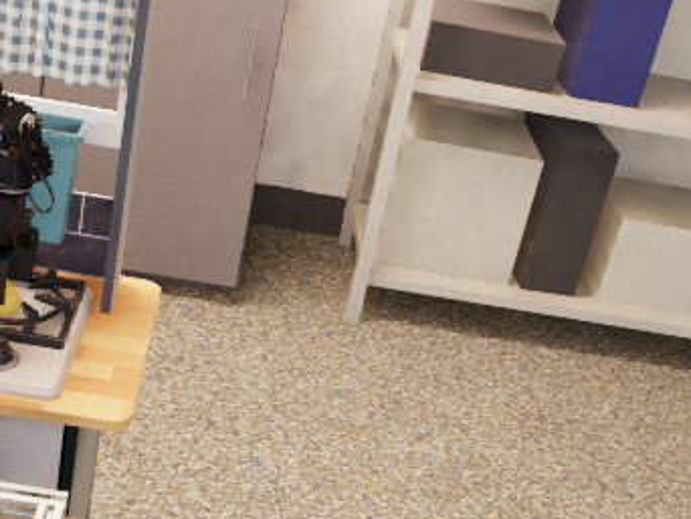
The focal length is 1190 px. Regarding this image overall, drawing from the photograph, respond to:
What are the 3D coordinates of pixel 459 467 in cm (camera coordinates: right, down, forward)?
(19.8, 36.2, 208.2)

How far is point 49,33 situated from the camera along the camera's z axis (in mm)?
1169

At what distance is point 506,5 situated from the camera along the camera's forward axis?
8.862 feet

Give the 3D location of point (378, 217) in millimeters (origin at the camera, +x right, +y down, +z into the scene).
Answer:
(66, -85, 2407)

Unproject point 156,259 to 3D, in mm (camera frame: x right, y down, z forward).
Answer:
(-384, 0, 2404)

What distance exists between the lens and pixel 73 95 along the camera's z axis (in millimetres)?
2256

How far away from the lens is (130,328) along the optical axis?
47.34 inches

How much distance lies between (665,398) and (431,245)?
0.57 metres

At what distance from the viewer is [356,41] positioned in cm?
272.0

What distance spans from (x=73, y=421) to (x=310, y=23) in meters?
1.79

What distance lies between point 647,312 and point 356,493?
0.93 meters

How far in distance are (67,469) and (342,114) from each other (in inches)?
71.12

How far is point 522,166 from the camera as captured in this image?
2.45 m

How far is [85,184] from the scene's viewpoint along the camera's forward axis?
233.1 centimetres

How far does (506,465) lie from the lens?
83.44 inches

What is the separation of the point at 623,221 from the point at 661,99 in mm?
261

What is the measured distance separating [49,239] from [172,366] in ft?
3.23

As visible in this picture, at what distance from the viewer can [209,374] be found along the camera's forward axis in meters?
2.19
